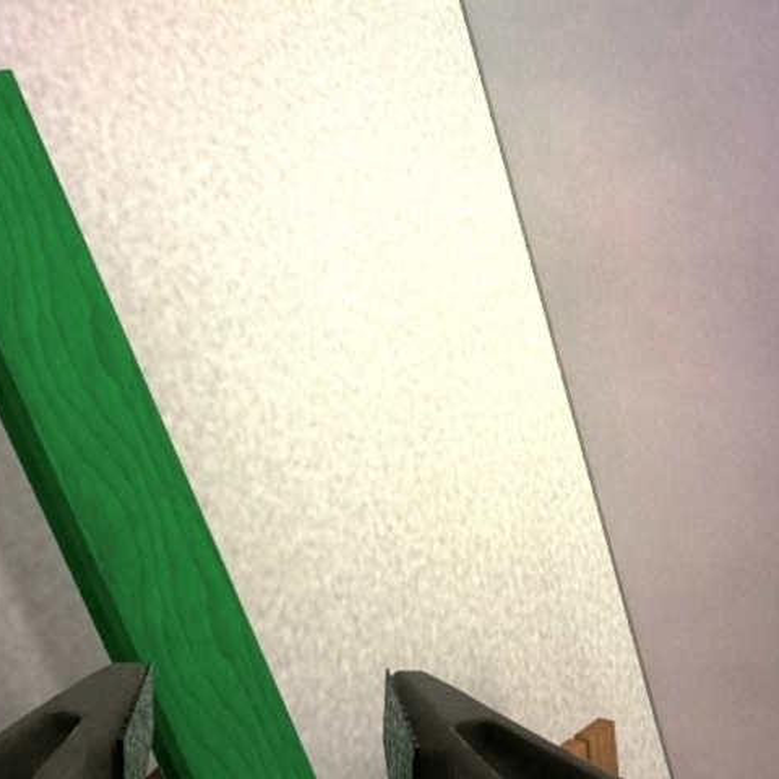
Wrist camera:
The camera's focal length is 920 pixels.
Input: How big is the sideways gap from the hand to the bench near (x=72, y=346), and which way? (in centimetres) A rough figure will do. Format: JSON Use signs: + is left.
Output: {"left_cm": 4}
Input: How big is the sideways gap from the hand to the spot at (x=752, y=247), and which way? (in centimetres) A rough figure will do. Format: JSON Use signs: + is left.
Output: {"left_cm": -18}
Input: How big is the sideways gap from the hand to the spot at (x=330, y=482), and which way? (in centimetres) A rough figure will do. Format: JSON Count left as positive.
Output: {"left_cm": -2}
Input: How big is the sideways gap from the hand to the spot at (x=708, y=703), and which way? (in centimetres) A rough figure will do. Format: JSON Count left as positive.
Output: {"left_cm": -19}
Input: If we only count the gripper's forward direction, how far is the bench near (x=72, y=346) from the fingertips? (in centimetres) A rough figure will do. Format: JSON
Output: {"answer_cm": 6}
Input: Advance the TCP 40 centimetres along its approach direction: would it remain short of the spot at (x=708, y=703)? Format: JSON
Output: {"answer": false}
